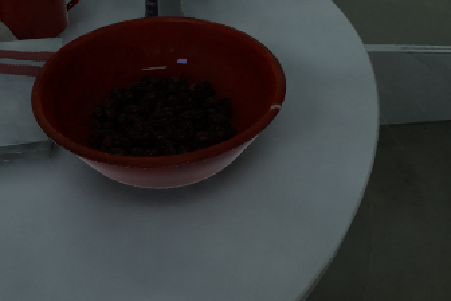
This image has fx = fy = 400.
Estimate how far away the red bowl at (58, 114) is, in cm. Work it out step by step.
Physical size ≈ 15.2 cm
Edge pixels: (31, 102), (283, 102)
Size in the image = 283 - 31 = 252 px
Depth = focal length * physical size / size in the image = 400 * 15.2 / 252 = 24.1 cm
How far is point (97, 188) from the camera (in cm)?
25.6
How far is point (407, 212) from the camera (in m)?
1.078
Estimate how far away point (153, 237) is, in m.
0.228
